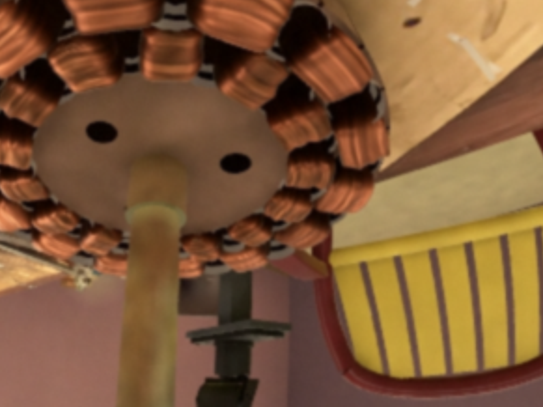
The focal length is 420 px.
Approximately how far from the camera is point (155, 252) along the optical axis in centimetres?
9.8

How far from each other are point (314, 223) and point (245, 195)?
28 millimetres

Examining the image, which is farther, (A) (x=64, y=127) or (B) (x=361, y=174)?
(B) (x=361, y=174)

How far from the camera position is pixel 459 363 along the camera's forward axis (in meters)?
0.677

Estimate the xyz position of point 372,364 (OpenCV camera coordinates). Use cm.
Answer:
(19.9, 29.2, 74.3)

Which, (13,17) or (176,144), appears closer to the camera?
(13,17)

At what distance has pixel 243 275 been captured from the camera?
2.390 feet

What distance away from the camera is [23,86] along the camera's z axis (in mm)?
82

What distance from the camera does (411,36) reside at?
0.113 meters

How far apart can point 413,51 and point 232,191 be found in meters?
0.071

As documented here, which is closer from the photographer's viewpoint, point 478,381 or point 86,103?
point 86,103

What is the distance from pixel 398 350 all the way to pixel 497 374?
0.193 meters

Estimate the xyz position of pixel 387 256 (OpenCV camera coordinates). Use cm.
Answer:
(21.2, 9.2, 74.9)

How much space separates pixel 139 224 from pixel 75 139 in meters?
0.029

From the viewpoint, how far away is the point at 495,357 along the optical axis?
0.651 metres

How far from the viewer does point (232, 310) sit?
2.262 ft

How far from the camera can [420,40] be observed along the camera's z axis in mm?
114

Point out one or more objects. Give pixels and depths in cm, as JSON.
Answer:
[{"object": "copper wound motor core", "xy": [247, 73], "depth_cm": 8.9}]
